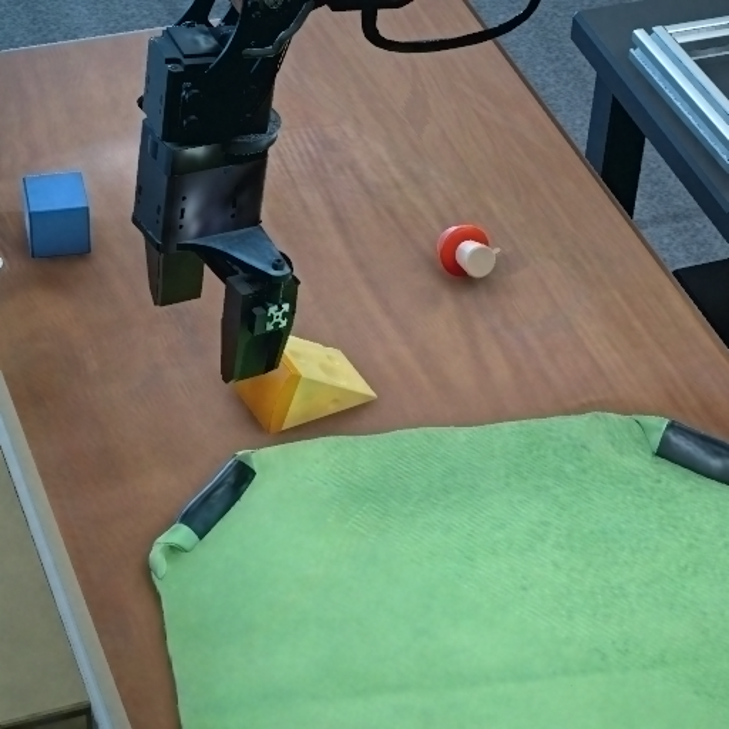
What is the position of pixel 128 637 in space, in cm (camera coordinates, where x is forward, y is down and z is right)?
(91.5, 11.0, -9.5)

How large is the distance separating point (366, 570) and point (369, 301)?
17.8 centimetres

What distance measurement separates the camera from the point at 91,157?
115.7 centimetres

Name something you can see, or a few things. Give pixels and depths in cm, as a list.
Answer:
- blue cube (50, 212): 107.7 cm
- yellow block (296, 393): 100.0 cm

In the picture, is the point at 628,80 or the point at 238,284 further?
the point at 628,80

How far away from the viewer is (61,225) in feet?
3.554

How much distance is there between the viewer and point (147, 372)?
1.036 metres

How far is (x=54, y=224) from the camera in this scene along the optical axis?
3.549 feet

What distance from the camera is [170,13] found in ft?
8.325

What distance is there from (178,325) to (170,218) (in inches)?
7.02

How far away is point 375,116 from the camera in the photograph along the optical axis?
3.926 ft

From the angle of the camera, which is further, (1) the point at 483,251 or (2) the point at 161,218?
(1) the point at 483,251

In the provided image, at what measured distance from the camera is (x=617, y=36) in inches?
53.51

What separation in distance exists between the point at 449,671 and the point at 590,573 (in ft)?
0.274

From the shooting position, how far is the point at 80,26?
2510 millimetres

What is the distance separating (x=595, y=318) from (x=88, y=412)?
0.811 ft

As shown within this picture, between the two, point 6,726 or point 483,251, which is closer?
point 6,726

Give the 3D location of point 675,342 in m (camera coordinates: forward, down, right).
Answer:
(1.070, -0.010, 0.147)
